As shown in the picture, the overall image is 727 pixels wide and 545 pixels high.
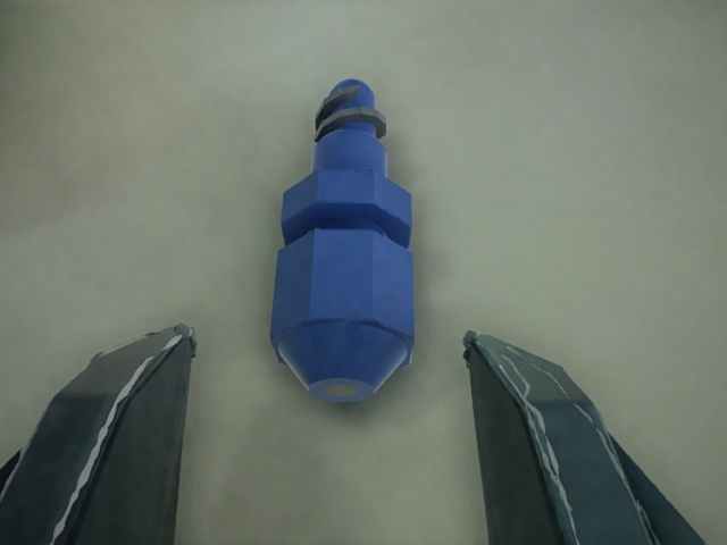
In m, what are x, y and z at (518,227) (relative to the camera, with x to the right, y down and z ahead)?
(0.030, -0.009, 0.136)

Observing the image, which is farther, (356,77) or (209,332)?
(356,77)

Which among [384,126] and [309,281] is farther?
[384,126]

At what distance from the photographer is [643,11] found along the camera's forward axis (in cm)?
16.8

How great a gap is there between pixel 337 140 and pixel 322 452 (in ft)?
0.176

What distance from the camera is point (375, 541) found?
10.6 centimetres

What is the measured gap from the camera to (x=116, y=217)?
5.41 inches

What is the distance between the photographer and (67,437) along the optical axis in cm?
6.7

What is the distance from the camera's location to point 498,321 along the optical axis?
12.5 cm

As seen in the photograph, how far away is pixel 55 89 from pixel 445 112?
0.087m

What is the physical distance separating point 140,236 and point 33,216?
0.022 metres

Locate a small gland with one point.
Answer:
(362, 292)

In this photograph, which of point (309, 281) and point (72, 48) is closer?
point (309, 281)

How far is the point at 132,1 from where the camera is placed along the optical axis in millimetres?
171

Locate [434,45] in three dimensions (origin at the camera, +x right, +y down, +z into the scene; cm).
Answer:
(1.6, -5.3, 16.2)

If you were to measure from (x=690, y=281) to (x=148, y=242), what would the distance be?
102mm

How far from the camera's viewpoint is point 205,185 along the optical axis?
5.57 inches

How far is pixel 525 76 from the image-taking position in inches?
6.18
